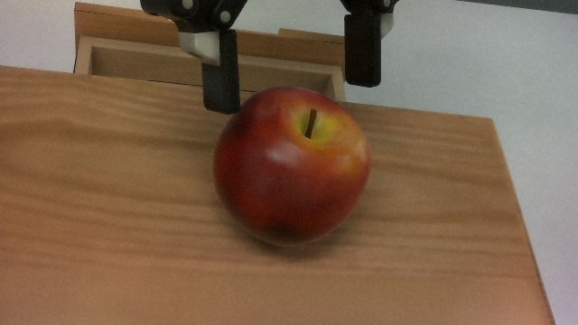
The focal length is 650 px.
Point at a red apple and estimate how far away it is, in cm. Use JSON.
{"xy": [273, 183], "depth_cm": 30.5}
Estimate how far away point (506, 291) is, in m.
0.38
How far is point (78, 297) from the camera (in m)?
0.32
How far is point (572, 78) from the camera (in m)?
1.05
